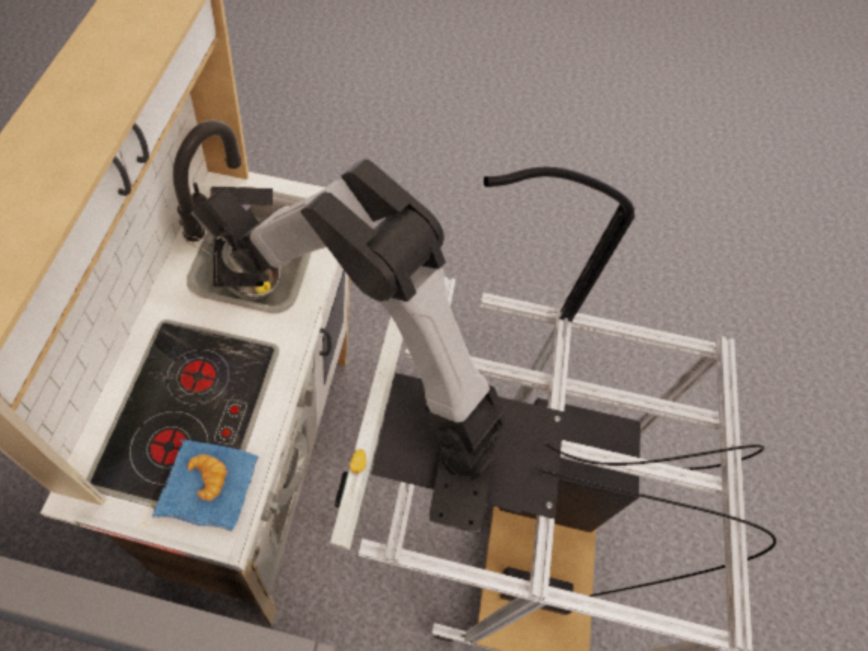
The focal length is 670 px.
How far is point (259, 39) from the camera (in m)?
2.391
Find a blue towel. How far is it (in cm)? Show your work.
Position in the image: (195, 510)
Edges: (194, 524), (217, 444)
Span in the image = √((217 − 194)² + (524 − 444)²) = 83 px
True span ≈ 10.9 cm
Depth = focal length × true span ÷ span in the image = 670 × 10.9 ÷ 83 = 88.0 cm
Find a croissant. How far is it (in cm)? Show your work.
Position in the image: (217, 473)
Edges: (201, 455), (217, 495)
Span in the image = √((217 − 201)² + (495 − 455)²) = 43 px
True span ≈ 5.9 cm
Depth = focal length × true span ÷ span in the image = 670 × 5.9 ÷ 43 = 91.9 cm
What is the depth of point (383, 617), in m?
1.432
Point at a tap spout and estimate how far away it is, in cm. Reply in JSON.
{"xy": [229, 145], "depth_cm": 107.3}
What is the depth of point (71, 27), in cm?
238.9
